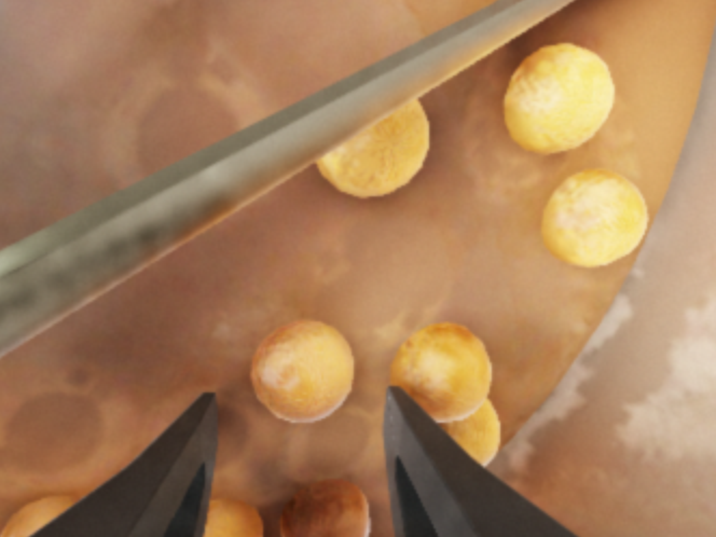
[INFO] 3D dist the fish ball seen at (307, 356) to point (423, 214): 2 inches
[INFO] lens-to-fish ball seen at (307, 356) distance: 4 inches
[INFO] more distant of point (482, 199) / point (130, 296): Point (482, 199)
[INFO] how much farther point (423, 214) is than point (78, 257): 3 inches
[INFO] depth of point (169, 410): 4 inches
